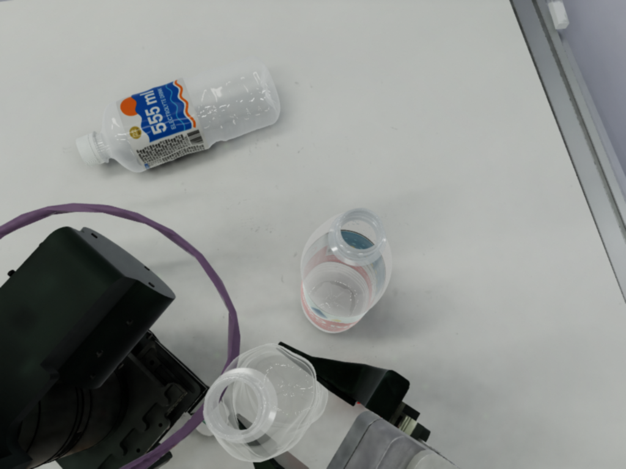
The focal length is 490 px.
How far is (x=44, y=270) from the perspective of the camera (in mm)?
204

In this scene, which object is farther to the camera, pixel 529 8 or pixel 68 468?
pixel 529 8

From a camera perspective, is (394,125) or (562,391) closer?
(562,391)

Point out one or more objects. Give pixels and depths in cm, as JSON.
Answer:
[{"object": "clear bottle", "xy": [249, 96], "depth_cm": 47.1}]

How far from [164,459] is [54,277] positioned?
0.237m

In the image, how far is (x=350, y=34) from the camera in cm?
57.5

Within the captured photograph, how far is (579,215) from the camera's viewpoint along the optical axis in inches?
20.16

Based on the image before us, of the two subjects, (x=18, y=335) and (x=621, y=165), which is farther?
(x=621, y=165)

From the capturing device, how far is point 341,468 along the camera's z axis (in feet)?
0.610

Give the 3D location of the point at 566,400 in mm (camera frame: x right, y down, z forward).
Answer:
(236, 155, 454)

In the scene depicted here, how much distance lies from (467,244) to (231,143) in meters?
0.270

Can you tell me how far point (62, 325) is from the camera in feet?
0.650

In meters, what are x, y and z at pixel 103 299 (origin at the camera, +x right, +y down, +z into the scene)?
(-0.088, 0.027, 0.205)

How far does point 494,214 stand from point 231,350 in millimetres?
355

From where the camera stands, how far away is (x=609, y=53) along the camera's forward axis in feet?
1.877

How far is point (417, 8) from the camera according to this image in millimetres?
589

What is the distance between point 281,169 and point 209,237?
10.5cm

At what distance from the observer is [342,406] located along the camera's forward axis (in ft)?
1.469
